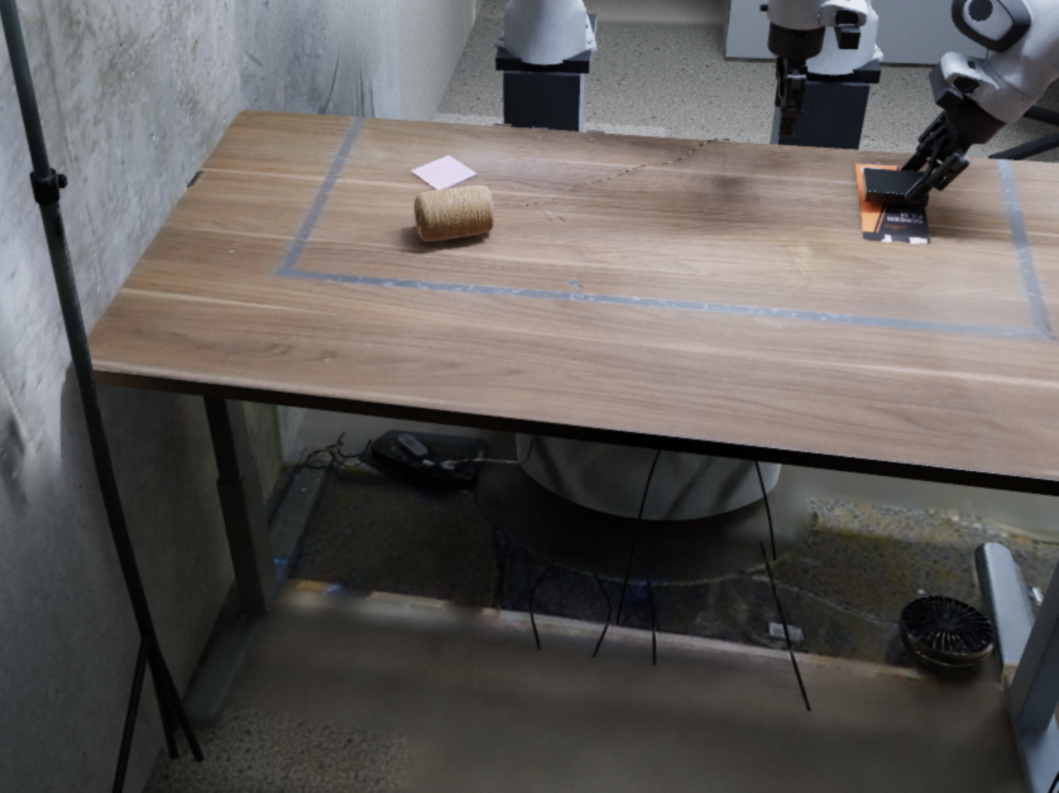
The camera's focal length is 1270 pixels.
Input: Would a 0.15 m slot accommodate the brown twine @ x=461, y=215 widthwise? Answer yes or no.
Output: yes
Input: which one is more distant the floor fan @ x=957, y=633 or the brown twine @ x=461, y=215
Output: the floor fan
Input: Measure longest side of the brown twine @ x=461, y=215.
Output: ~0.12 m
